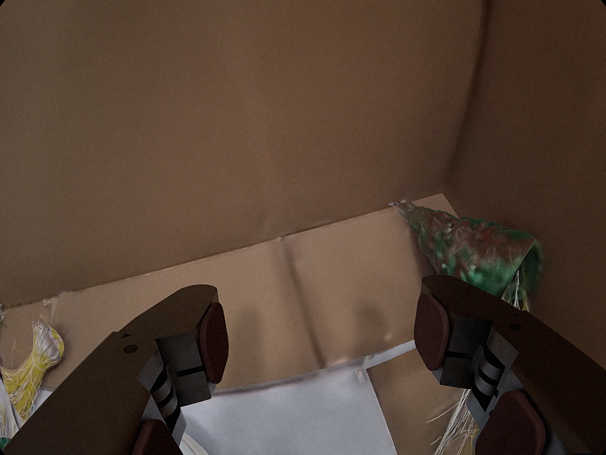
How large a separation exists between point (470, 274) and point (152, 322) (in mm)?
221

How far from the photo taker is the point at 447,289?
10.0 cm

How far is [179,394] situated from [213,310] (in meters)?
0.04

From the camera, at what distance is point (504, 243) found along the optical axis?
0.556 feet

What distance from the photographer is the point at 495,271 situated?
16.5cm

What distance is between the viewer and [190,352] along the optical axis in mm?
77

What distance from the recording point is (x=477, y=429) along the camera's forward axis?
15.1 centimetres

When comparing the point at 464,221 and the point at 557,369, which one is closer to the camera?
the point at 557,369

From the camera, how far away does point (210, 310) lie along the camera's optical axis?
0.314ft

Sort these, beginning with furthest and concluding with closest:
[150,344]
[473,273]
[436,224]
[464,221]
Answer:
1. [436,224]
2. [464,221]
3. [473,273]
4. [150,344]

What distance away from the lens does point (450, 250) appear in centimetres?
21.6

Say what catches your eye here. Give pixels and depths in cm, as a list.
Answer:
- green tree figurine [455, 237]: 21.2 cm

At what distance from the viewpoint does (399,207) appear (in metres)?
0.31

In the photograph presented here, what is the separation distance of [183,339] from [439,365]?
9.6cm

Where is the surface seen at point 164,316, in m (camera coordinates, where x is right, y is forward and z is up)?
(-0.053, 0.085, -0.034)

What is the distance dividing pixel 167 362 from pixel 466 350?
107mm

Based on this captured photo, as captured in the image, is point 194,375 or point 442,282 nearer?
point 194,375

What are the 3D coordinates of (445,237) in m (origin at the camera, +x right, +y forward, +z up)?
(0.137, 0.222, -0.010)
